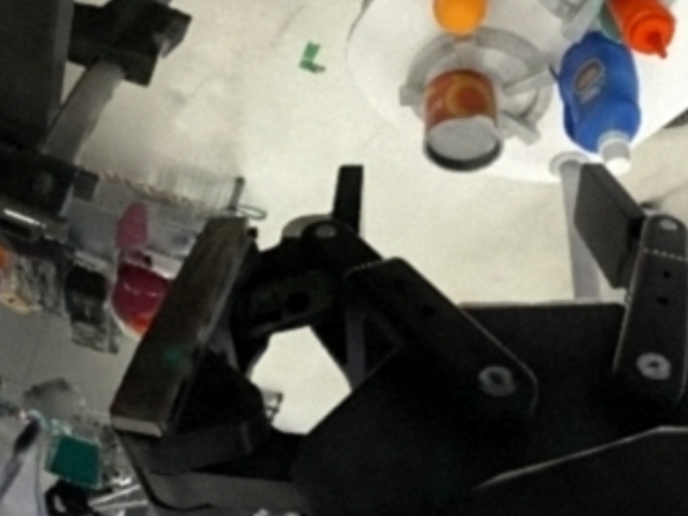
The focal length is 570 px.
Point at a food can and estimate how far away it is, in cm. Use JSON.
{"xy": [454, 94], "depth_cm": 43.3}
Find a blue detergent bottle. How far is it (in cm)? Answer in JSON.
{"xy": [607, 70], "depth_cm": 38.6}
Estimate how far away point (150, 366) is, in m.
0.08
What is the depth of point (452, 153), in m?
0.47
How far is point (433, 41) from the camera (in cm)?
45.4
